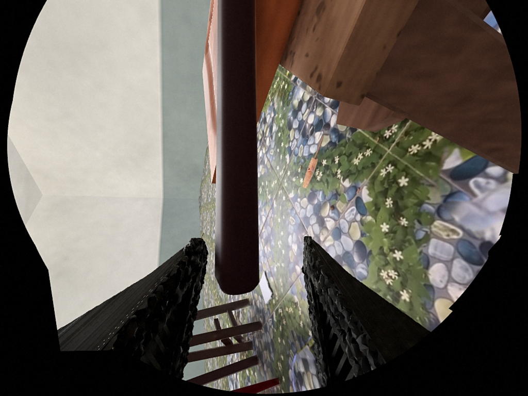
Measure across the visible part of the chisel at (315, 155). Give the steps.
Physical size ≈ 19.3 cm
Endpoints: (305, 187), (322, 135)
Size in the image = √((322 − 305)² + (187 − 135)²) = 55 px
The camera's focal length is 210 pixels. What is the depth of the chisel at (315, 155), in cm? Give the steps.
Depth = focal length × physical size / size in the image = 210 × 19.3 / 55 = 73.7 cm
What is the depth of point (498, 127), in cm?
9.7
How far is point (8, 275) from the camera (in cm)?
1.2
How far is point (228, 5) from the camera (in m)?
0.078
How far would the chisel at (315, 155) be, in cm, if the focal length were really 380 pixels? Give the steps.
Depth = focal length × physical size / size in the image = 380 × 19.3 / 55 = 133.3 cm
